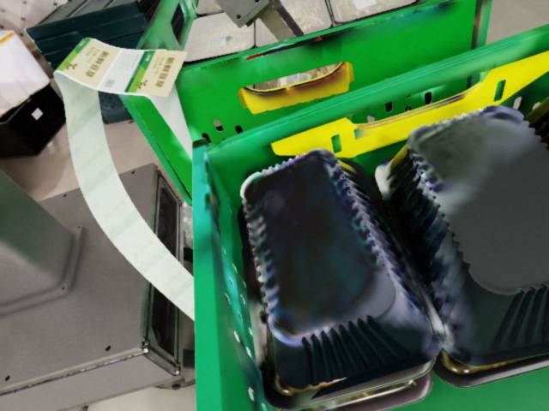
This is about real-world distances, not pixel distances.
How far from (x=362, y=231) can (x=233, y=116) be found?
261mm

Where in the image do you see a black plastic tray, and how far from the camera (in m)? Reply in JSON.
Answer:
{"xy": [497, 298], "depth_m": 0.209}

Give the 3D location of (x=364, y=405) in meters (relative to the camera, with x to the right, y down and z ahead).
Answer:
(0.070, 0.154, 0.293)

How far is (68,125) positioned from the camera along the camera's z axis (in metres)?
0.462

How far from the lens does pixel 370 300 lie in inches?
8.89

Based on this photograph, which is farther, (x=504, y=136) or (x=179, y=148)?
(x=179, y=148)

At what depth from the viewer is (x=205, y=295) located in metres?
0.221

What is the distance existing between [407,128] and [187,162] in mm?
286

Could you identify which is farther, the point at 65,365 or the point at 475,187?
the point at 65,365

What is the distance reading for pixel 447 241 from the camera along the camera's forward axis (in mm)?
242

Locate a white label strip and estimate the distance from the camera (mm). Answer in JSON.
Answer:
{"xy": [91, 174], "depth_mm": 526}

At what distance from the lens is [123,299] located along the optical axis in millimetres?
738

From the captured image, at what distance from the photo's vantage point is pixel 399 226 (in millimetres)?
302

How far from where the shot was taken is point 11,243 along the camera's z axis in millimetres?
703

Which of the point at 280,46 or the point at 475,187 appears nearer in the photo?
the point at 475,187

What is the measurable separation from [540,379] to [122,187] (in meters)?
0.549

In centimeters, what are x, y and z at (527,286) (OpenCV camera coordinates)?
(13.6, 4.3, 20.4)

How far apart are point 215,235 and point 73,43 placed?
74.16 inches

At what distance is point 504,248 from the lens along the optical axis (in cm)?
21.9
